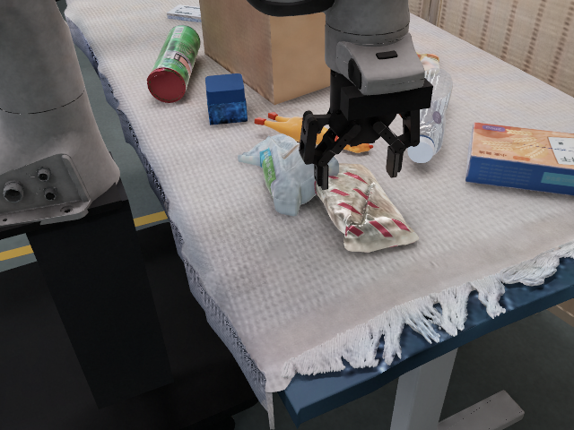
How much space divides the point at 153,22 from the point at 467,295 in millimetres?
1024

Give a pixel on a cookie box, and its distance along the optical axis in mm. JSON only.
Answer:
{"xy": [503, 146], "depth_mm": 787}

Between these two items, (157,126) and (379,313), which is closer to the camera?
(379,313)

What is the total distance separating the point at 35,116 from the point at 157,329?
16.80 inches

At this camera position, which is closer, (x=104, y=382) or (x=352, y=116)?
(x=352, y=116)

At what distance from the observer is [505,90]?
1.017 meters

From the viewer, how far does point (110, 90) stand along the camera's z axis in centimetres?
110.1

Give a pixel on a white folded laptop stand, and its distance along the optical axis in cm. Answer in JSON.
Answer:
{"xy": [193, 16], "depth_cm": 131.6}

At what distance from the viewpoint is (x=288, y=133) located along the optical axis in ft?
2.878

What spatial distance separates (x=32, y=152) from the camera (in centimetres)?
70.9

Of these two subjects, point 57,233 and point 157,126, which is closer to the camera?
point 57,233

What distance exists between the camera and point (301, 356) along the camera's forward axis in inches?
22.34

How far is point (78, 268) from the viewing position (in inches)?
32.39

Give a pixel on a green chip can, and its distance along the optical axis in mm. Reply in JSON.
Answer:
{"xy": [176, 55], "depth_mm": 1014}

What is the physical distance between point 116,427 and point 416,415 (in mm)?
596

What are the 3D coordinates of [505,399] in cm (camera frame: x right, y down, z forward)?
(50.5, 42.6, 130.3)

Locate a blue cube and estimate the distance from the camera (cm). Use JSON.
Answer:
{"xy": [223, 107], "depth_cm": 92.6}

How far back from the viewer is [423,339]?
59.0 cm

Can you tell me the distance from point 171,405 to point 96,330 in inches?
13.76

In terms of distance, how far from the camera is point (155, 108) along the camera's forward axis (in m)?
0.993

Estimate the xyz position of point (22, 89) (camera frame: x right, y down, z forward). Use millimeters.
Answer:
(-312, -149, 665)
